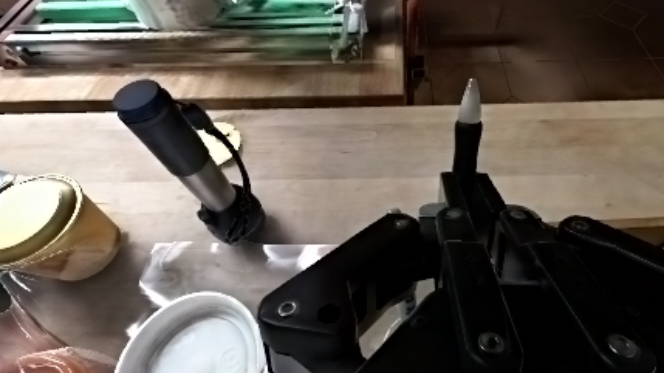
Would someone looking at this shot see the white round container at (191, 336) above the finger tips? no
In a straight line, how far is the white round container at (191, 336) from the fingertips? ~225 mm
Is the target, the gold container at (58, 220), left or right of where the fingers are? left
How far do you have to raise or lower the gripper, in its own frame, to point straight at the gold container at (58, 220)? down: 52 mm
